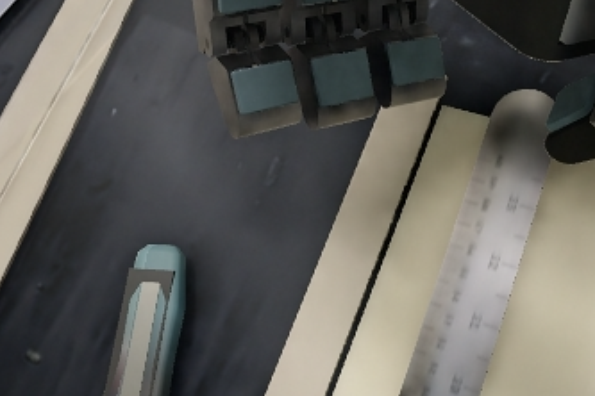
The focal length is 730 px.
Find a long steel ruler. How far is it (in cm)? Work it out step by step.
Pixel: (519, 170)
Edge pixels: (432, 293), (503, 316)
Size in pixels = sqrt((503 - 432)^2 + (316 - 293)^2) = 75 px
Actual size ≈ 2.9 cm
Distance = focal length * actual size / size in pixels = 730 * 2.9 / 75 = 28.2 cm
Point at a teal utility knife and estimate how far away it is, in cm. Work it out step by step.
Pixel: (152, 359)
Edge pixels: (109, 373), (171, 387)
Size in pixels = sqrt((171 - 109)^2 + (387 - 373)^2) = 64 px
Actual size ≈ 2.8 cm
Distance = focal length * actual size / size in pixels = 730 * 2.8 / 64 = 31.9 cm
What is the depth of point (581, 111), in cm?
24.2
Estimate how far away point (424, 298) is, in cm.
30.2
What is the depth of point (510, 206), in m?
0.304
